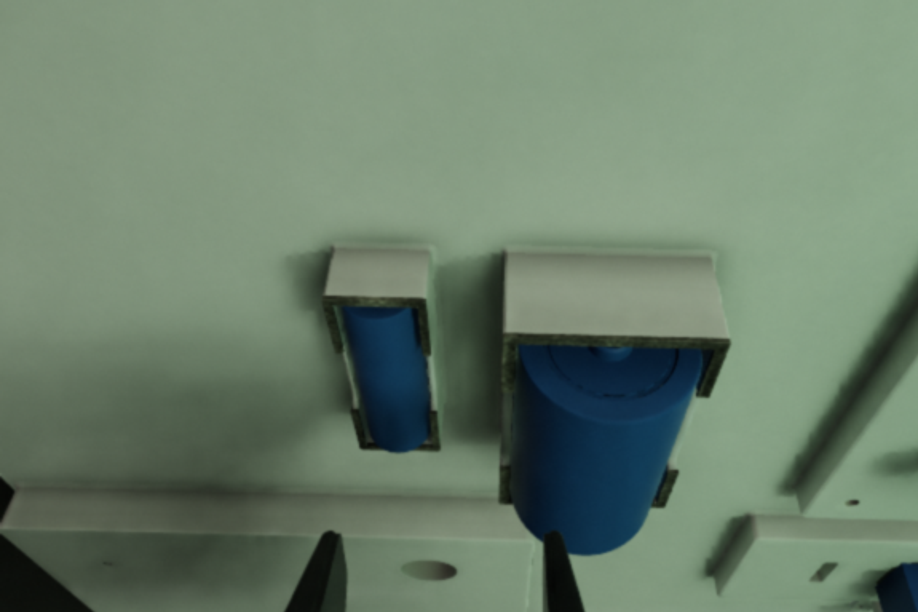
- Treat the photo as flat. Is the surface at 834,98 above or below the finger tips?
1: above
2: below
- 1
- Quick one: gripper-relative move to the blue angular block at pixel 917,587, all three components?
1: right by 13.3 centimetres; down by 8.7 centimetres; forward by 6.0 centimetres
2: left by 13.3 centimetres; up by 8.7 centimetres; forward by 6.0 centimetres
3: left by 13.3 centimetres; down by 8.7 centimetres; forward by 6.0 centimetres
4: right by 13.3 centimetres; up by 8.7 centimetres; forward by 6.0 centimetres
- 1
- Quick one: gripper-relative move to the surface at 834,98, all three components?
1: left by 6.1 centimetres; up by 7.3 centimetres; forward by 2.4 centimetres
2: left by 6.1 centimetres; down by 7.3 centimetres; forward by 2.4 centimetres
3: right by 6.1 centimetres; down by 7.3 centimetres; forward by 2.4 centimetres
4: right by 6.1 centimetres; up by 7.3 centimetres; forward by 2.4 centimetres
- 4
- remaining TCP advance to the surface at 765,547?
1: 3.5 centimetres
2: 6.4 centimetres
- 2
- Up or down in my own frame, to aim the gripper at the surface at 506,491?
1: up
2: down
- 2
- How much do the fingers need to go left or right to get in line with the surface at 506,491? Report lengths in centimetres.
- right by 1.1 centimetres
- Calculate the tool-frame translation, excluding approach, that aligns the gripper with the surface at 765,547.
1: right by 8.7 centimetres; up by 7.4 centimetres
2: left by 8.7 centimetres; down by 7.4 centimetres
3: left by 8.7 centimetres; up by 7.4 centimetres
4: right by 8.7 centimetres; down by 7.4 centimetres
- 4
